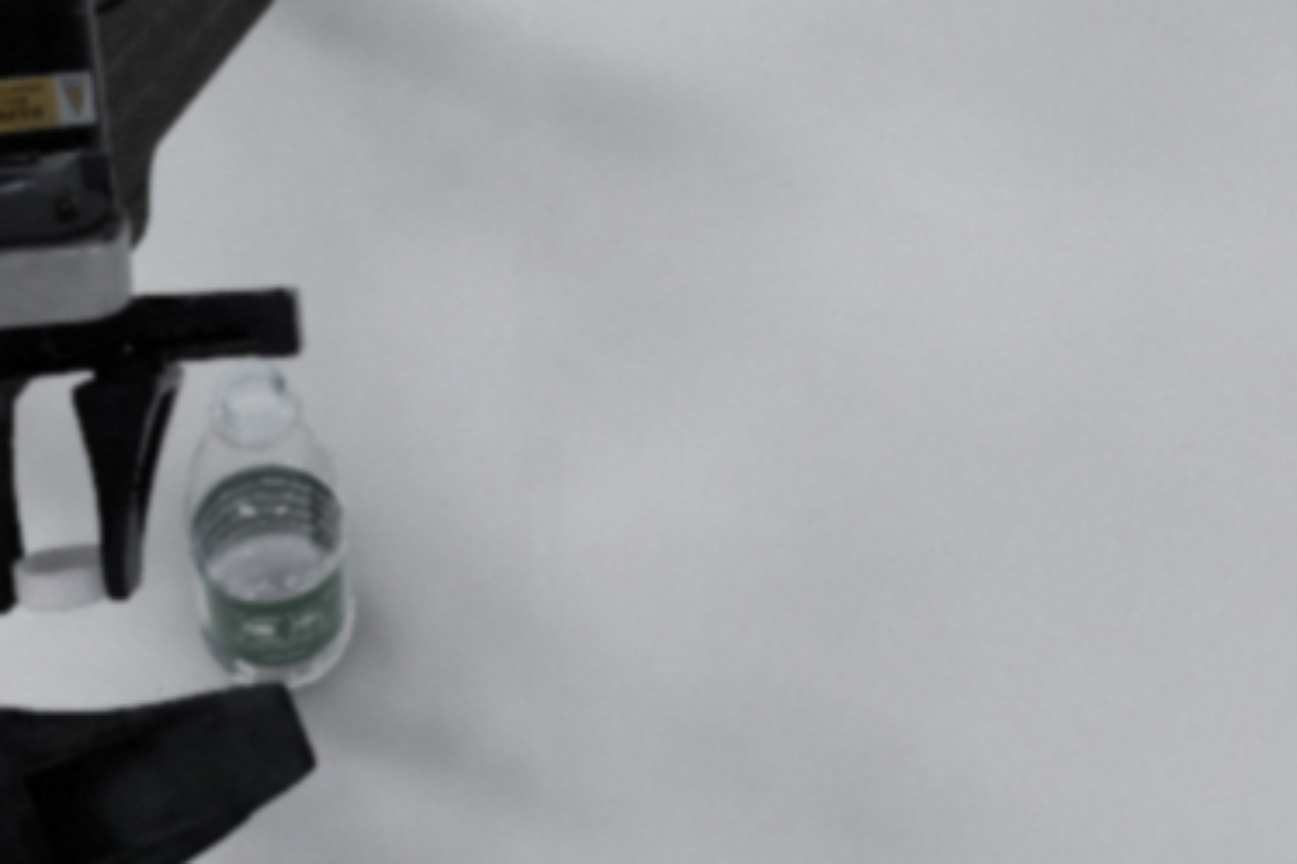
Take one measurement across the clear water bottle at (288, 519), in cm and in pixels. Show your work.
Actual span ≈ 5.8 cm
Edge pixels: (187, 527), (345, 516)
Span in the image = √((345 - 187)² + (527 - 516)²) = 158 px
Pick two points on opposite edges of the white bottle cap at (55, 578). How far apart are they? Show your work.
Actual span ≈ 2.8 cm
Edge pixels: (14, 585), (103, 571)
Span in the image = √((103 - 14)² + (585 - 571)²) = 90 px
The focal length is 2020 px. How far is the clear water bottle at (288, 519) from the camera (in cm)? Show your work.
Distance from the camera = focal length × actual span / span in the image = 2020 × 5.8 / 158 = 74.2 cm
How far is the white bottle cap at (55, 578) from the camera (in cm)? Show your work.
Distance from the camera = focal length × actual span / span in the image = 2020 × 2.8 / 90 = 62.8 cm
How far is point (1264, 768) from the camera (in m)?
0.81
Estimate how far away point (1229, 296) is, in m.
0.96
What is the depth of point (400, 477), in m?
0.88
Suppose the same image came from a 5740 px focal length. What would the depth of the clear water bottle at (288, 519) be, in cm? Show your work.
Distance from the camera = focal length × actual span / span in the image = 5740 × 5.8 / 158 = 210.7 cm
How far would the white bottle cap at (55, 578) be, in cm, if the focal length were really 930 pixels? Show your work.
Distance from the camera = focal length × actual span / span in the image = 930 × 2.8 / 90 = 28.9 cm
